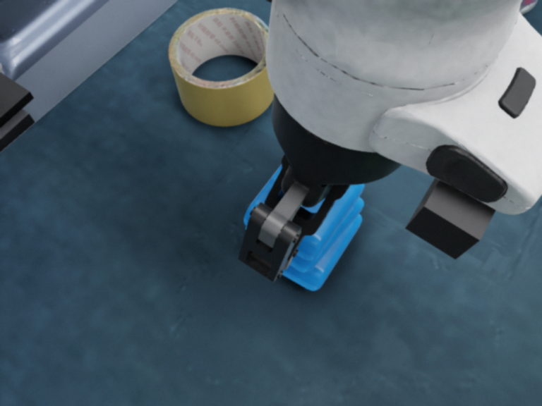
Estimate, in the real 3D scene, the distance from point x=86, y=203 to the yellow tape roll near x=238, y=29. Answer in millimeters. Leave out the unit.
203

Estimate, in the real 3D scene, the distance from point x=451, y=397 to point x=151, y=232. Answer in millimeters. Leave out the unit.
255

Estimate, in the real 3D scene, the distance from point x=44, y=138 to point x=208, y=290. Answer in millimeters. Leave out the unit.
212

